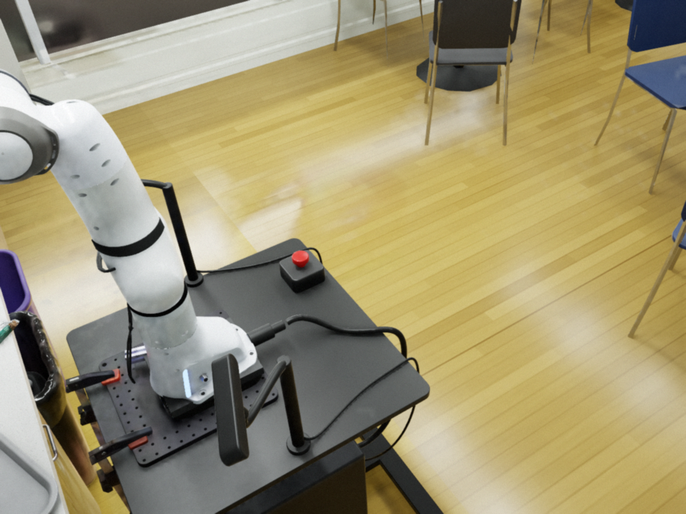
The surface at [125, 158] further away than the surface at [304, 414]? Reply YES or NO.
NO
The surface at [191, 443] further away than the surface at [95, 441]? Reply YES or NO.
NO
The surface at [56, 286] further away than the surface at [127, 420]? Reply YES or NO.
YES
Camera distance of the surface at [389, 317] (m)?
Seen from the camera, the surface at [389, 317] lies at a depth of 2.60 meters.
